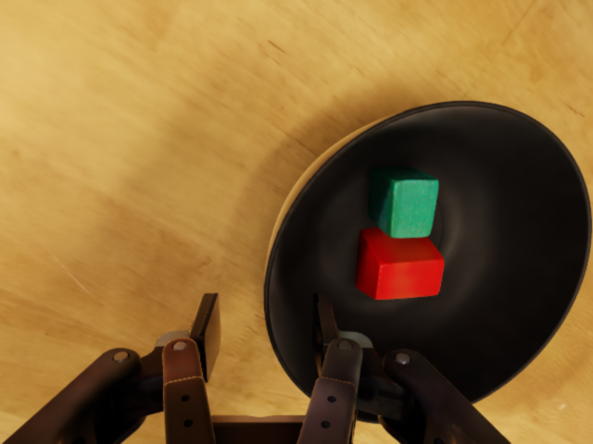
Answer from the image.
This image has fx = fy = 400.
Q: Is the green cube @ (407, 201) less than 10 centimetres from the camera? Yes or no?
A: no
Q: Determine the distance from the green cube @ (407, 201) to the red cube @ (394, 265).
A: 3.6 centimetres
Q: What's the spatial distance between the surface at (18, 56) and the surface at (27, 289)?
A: 12.3 centimetres
